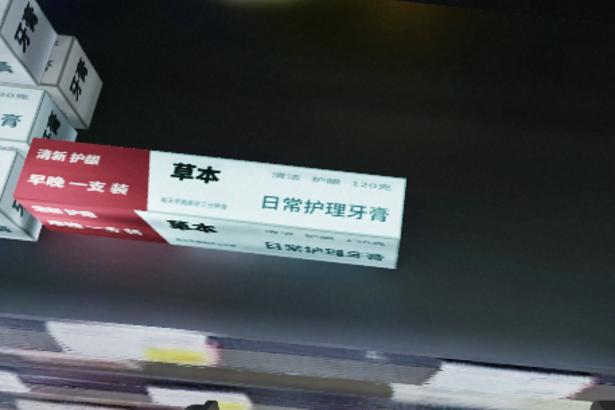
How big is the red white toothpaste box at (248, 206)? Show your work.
Real span ≈ 22.5 cm
Edges: (17, 181), (402, 223)
Apparent span = √((402 − 17)² + (223 − 181)²) = 387 px
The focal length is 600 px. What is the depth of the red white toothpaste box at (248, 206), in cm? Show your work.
Distance from the camera = focal length × real span ÷ apparent span = 600 × 22.5 ÷ 387 = 34.9 cm
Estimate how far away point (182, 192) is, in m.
0.352
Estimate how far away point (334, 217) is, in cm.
35.1
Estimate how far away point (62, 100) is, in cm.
38.6
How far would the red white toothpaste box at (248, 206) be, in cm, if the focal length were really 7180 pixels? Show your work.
Distance from the camera = focal length × real span ÷ apparent span = 7180 × 22.5 ÷ 387 = 417.4 cm
